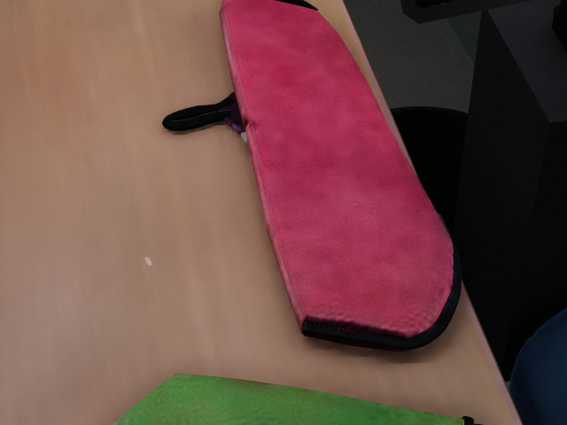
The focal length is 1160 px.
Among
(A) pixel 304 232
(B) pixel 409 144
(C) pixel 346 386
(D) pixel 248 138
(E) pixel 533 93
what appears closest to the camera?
(C) pixel 346 386

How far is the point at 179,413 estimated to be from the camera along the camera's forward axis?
0.558m

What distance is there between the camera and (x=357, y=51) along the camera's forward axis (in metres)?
0.812

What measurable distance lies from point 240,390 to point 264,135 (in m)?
0.201

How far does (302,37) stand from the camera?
78.1 cm

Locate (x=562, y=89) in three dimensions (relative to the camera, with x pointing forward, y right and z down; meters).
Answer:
(0.783, 0.188, -0.083)

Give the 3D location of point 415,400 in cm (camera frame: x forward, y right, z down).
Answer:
(60.1, 6.8, 9.8)

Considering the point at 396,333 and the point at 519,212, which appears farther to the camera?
the point at 519,212

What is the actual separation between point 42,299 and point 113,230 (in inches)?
2.51

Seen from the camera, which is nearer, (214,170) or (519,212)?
(214,170)

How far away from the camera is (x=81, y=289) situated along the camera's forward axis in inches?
25.92

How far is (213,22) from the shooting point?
838mm

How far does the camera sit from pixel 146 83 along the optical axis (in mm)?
789

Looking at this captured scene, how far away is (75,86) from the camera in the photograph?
78.8 centimetres

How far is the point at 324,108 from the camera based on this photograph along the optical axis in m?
0.732

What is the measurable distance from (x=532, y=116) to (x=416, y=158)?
0.613 meters

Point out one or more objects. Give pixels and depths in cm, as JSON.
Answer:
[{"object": "pink cloth", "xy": [314, 192], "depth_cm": 67.8}]

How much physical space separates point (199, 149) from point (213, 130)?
20 mm
